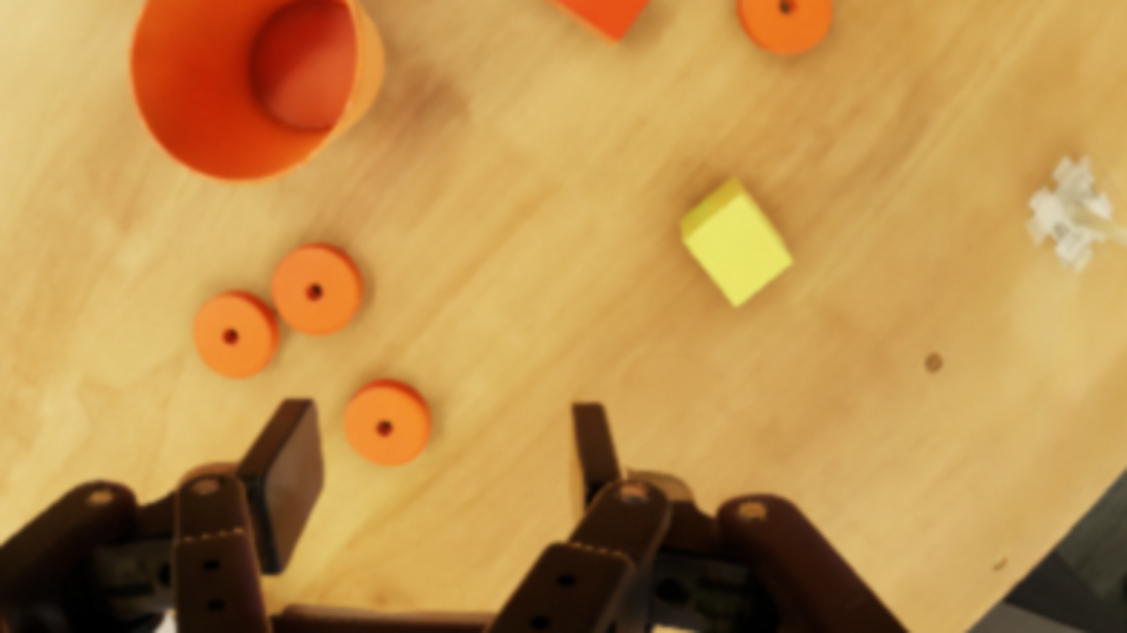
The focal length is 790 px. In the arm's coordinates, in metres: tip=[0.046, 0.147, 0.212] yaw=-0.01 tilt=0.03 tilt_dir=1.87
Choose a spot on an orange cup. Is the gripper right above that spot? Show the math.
Orange cup: pixel (244, 65)
Where the gripper would land: (486, 274)
Offset right in the image: about -0.096 m
Offset up in the image: about 0.087 m
Image right, in the arm's axes = (cos(yaw), sin(yaw)) = (cos(-0.01), sin(-0.01)) = (1.000, -0.010)
Image up, in the arm's axes = (-sin(yaw), cos(yaw)) = (0.010, 1.000)
Move = offset right * image right + offset up * image up = -0.096 * (1.000, -0.010) + 0.087 * (0.010, 1.000) = (-0.095, 0.088) m
Target = tip + move = (0.046, 0.147) + (-0.095, 0.088) = (-0.049, 0.235) m
Distance to move = sqrt((-0.095)^2 + 0.088^2) = 0.129 m
Lined up (within 0.02 m)? 0.129 >= 0.02, so no
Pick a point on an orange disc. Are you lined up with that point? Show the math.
Orange disc: pixel (235, 362)
Where the gripper would land: (486, 274)
Offset right in the image: about -0.108 m
Offset up in the image: about -0.036 m
Image right, in the arm's axes = (cos(yaw), sin(yaw)) = (cos(-0.01), sin(-0.01)) = (1.000, -0.010)
Image up, in the arm's axes = (-sin(yaw), cos(yaw)) = (0.010, 1.000)
Move = offset right * image right + offset up * image up = -0.108 * (1.000, -0.010) + (-0.036) * (0.010, 1.000) = (-0.108, -0.035) m
Target = tip + move = (0.046, 0.147) + (-0.108, -0.035) = (-0.062, 0.112) m
Distance to move = sqrt((-0.108)^2 + (-0.035)^2) = 0.114 m
Lined up (within 0.02 m)? 0.114 >= 0.02, so no
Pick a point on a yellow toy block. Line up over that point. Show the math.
Yellow toy block: pixel (726, 241)
Where the gripper would land: (486, 274)
Offset right in the image: about 0.090 m
Offset up in the image: about 0.020 m
Image right, in the arm's axes = (cos(yaw), sin(yaw)) = (cos(-0.01), sin(-0.01)) = (1.000, -0.010)
Image up, in the arm's axes = (-sin(yaw), cos(yaw)) = (0.010, 1.000)
Move = offset right * image right + offset up * image up = 0.090 * (1.000, -0.010) + 0.020 * (0.010, 1.000) = (0.090, 0.019) m
Target = tip + move = (0.046, 0.147) + (0.090, 0.019) = (0.136, 0.166) m
Distance to move = sqrt(0.090^2 + 0.019^2) = 0.092 m
Lined up already (within 0.02 m)? 0.092 >= 0.02, so no
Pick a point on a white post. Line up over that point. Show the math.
White post: pixel (1082, 212)
Where the gripper would land: (486, 274)
Offset right in the image: about 0.267 m
Offset up in the image: about 0.037 m
Image right, in the arm's axes = (cos(yaw), sin(yaw)) = (cos(-0.01), sin(-0.01)) = (1.000, -0.010)
Image up, in the arm's axes = (-sin(yaw), cos(yaw)) = (0.010, 1.000)
Move = offset right * image right + offset up * image up = 0.267 * (1.000, -0.010) + 0.037 * (0.010, 1.000) = (0.267, 0.034) m
Target = tip + move = (0.046, 0.147) + (0.267, 0.034) = (0.313, 0.181) m
Distance to move = sqrt(0.267^2 + 0.034^2) = 0.269 m
Lined up already (within 0.02 m)? 0.269 >= 0.02, so no
